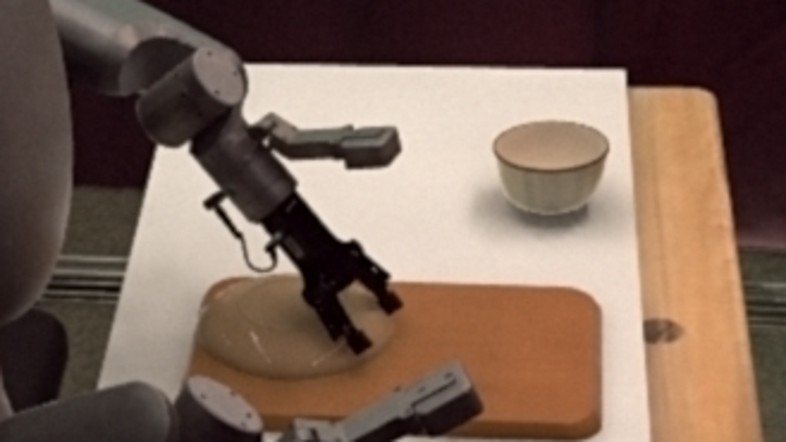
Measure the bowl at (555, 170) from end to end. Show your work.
Physical size ≈ 10.6 cm
Opposite edges: (496, 169), (604, 169)
Size in the image = 604 − 496 = 108 px
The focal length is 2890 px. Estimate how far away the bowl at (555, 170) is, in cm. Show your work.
Depth = focal length × physical size / size in the image = 2890 × 10.6 / 108 = 283.6 cm
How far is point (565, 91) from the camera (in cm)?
312.5
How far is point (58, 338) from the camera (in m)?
3.120
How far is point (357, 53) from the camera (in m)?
4.174
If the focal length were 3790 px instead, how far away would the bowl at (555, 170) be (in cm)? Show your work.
Depth = focal length × physical size / size in the image = 3790 × 10.6 / 108 = 372.0 cm
